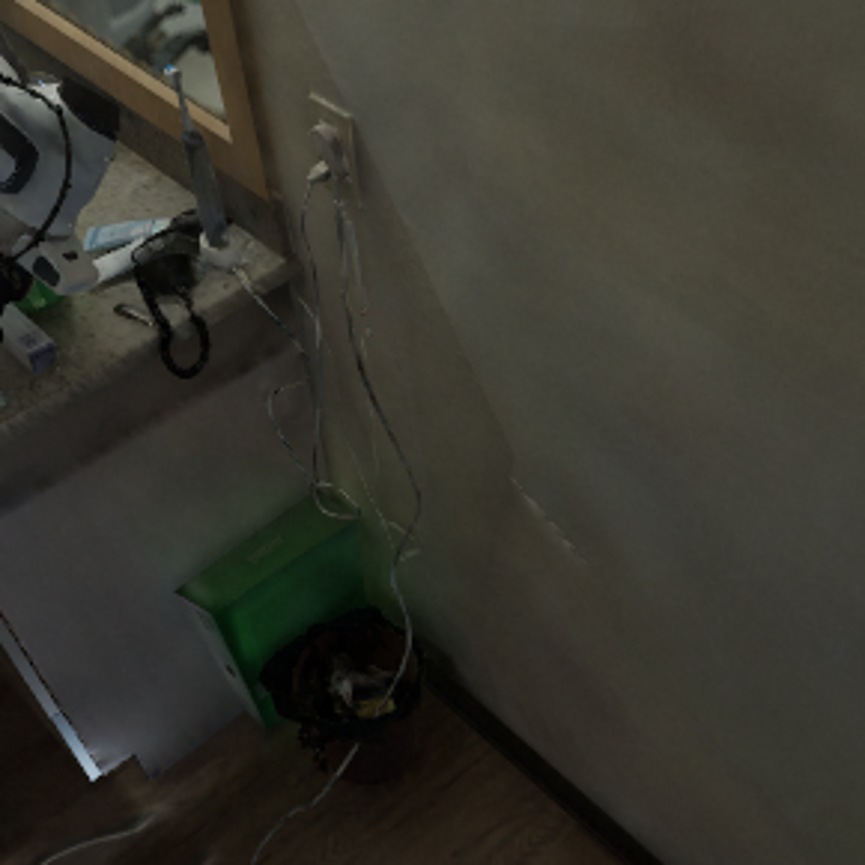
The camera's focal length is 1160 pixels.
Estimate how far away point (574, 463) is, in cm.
129.2
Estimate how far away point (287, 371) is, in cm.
164.3
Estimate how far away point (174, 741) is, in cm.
195.6
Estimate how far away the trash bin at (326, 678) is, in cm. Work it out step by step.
Physical span: about 29.2 cm
Opposite edges: (313, 625), (407, 766)
Span in the image = sqrt((407 - 313)^2 + (766 - 625)^2) = 169 px
Distance from the camera = focal length * physical span / span in the image = 1160 * 29.2 / 169 = 200.4 cm
